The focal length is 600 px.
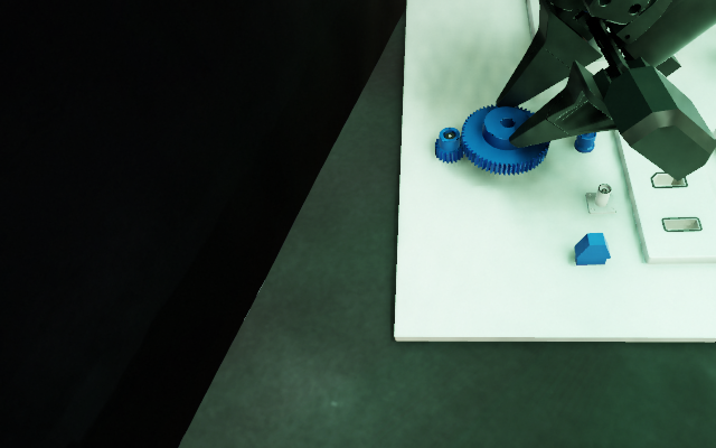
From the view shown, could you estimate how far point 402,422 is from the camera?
1.171ft

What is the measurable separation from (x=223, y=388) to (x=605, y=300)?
248 millimetres

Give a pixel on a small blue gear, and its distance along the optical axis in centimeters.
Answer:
(453, 149), 45.1 centimeters

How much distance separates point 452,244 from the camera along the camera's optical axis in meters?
0.416

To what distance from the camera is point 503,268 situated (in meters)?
0.400

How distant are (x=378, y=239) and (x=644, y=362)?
0.188 metres

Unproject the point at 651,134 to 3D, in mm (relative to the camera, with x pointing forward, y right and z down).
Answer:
(303, 148, -45)

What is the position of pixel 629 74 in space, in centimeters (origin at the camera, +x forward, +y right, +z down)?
(31.7, 14.3, -7.9)

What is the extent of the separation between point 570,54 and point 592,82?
0.217 ft

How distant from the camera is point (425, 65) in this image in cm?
52.7

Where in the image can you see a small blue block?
(587, 248)

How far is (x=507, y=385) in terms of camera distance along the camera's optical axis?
36.1 centimetres

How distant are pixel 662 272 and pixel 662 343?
0.046 metres

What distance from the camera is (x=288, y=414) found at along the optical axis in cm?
37.0

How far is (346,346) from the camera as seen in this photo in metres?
0.391

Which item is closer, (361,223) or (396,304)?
(396,304)

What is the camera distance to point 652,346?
36.2cm

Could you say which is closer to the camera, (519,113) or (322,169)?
(519,113)

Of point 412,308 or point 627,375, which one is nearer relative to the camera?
point 627,375
